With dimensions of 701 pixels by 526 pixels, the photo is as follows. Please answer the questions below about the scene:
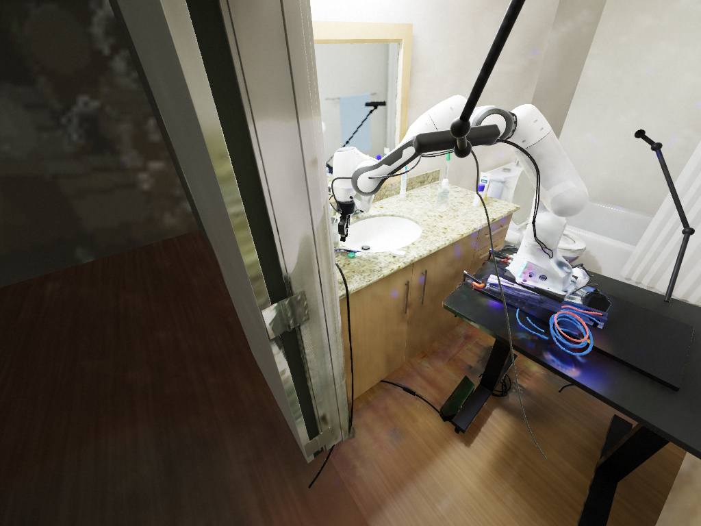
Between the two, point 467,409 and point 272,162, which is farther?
point 467,409

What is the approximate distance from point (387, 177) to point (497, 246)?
1.007 m

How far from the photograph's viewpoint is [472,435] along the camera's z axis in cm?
139.0

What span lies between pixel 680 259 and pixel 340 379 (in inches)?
53.90

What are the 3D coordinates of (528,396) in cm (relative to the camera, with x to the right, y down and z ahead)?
(96.6, 72.2, 153.6)

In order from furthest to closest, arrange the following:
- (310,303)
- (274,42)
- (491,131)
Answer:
(310,303) > (491,131) > (274,42)

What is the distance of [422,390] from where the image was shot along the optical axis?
159.1 centimetres

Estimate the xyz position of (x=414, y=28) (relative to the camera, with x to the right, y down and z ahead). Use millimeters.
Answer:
(298, -1093, 1321)

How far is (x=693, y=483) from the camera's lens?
1064mm

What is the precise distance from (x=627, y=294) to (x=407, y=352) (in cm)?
95.4

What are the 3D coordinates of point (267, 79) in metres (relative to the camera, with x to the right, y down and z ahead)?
(-0.155, -0.342, 0.527)

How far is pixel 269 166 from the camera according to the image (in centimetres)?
60.0

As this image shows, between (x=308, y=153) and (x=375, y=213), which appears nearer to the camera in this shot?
(x=308, y=153)

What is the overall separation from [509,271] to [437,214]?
1.626 ft

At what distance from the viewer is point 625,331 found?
0.923 m

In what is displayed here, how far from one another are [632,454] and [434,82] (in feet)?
6.045

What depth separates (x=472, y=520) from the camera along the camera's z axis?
1134mm

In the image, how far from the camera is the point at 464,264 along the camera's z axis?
1.477 m

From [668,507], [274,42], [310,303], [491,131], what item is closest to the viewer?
[274,42]

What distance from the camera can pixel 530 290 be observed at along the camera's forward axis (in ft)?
3.439

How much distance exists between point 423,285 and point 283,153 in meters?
0.898

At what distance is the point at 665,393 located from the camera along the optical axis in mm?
768

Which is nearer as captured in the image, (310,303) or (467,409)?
(310,303)
